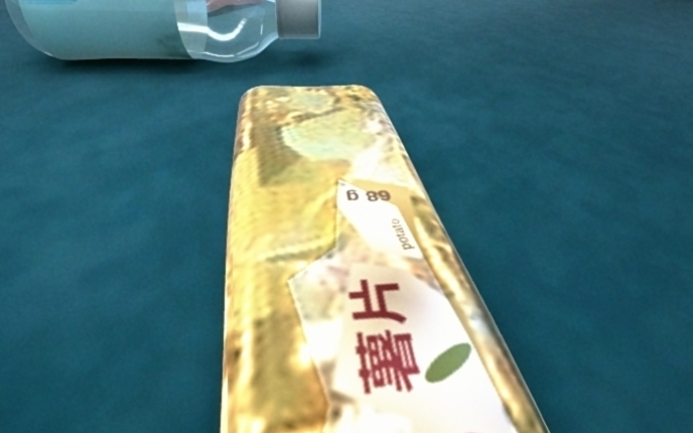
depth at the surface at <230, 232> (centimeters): 10.4
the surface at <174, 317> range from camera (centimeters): 11.8
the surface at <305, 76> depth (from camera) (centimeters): 23.6
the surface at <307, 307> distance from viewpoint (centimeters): 8.5
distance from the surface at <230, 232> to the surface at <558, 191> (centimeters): 12.9
